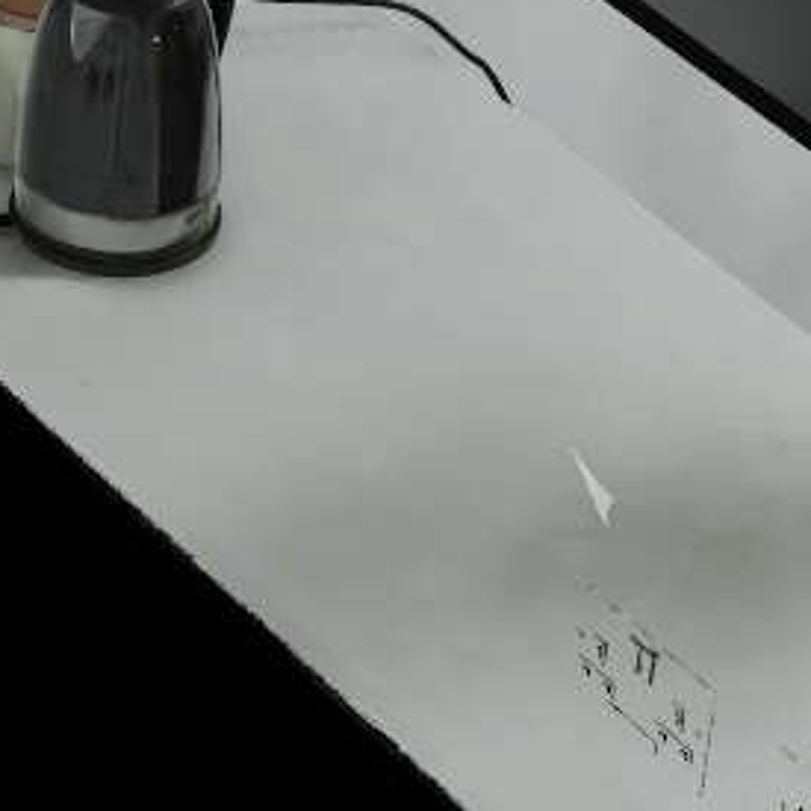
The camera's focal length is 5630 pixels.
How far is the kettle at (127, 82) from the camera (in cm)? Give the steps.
Physical size ≈ 14.9 cm
Edge pixels: (26, 74), (220, 91)
Size in pixels = √((220 - 26)² + (91 - 74)²) = 195 px
Distance from the camera = focal length × physical size / size in pixels = 5630 × 14.9 / 195 = 430.2 cm
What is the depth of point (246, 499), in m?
4.104
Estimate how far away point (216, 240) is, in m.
4.390
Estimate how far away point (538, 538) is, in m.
4.084
